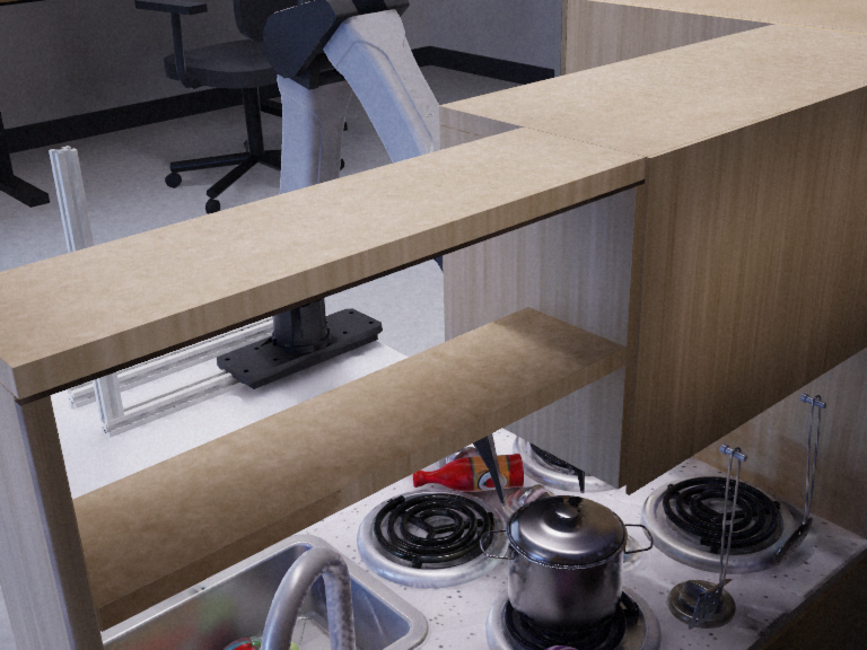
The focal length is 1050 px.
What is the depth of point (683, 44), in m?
0.917
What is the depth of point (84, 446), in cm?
110.0
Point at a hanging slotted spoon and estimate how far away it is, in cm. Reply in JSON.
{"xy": [797, 539], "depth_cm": 82.6}
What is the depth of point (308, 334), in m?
1.218
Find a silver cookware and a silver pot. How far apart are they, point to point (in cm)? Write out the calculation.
Silver cookware: at (584, 534), depth ≈ 79.1 cm
Silver pot: at (563, 603), depth ≈ 78.8 cm
Difference across the image ≈ 5.3 cm
Depth difference = 79.1 - 78.8 = 0.3 cm
Total distance = √(difference across the image² + depth difference²) = √(5.3² + 0.3²) = 5.3 cm
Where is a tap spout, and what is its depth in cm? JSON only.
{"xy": [341, 632], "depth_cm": 68.2}
